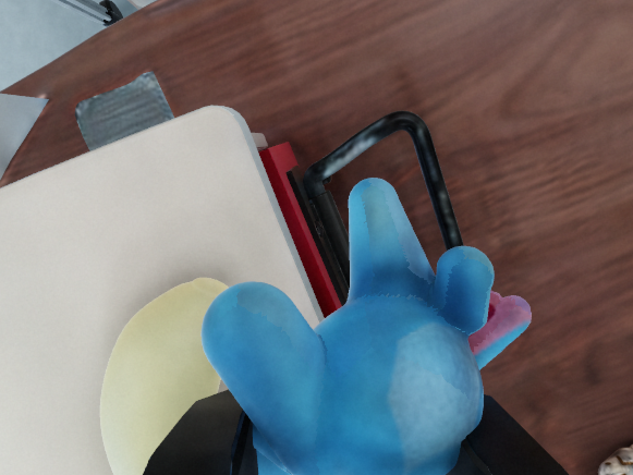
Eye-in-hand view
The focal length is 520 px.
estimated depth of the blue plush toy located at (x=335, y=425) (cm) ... 9.3
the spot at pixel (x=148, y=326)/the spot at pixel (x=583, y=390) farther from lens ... spot at pixel (x=583, y=390)
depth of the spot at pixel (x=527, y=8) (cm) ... 25.6
